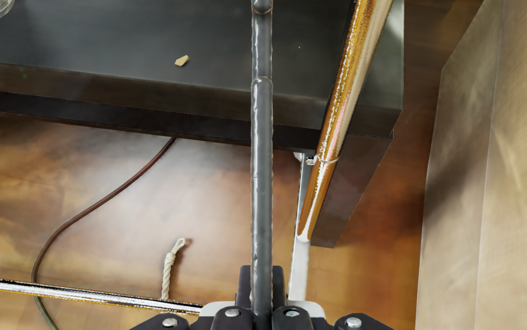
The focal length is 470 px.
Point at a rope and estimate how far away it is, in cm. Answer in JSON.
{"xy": [168, 260], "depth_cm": 78.3}
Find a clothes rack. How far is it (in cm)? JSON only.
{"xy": [357, 48], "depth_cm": 29.2}
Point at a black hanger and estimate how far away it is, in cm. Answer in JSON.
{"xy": [262, 208], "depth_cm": 14.6}
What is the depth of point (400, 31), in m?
0.435
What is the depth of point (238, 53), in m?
0.423
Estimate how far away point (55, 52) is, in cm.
42.2
